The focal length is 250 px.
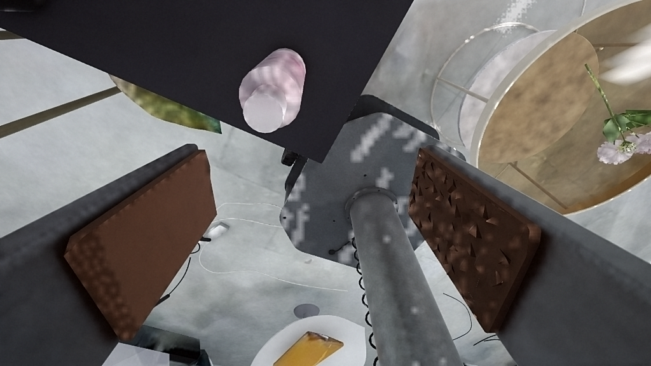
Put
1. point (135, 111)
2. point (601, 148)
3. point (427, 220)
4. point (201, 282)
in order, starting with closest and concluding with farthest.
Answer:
point (427, 220)
point (601, 148)
point (135, 111)
point (201, 282)

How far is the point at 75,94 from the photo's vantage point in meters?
0.998

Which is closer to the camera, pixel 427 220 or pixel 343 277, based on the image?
pixel 427 220

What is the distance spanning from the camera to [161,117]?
0.464 metres

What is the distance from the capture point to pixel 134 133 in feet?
3.590

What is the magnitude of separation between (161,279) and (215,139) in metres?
1.180

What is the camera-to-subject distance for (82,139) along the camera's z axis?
1098 mm

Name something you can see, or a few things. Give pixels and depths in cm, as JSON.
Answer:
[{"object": "pink bottle", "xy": [283, 73], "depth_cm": 15.5}, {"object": "pale pink flowers", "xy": [609, 157], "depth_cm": 65.6}]

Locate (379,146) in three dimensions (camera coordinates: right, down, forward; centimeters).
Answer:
(16.5, -11.2, 77.2)

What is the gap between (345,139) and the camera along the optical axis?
2.475 ft

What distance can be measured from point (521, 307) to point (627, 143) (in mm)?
912

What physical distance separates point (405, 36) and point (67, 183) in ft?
5.463

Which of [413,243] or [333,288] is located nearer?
[413,243]

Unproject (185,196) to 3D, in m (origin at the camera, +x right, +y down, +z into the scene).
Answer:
(-0.038, 0.004, 0.068)

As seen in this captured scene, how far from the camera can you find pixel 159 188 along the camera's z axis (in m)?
0.057

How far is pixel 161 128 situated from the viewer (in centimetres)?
108.7

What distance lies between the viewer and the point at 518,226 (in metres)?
0.042

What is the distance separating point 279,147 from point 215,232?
2.080 feet
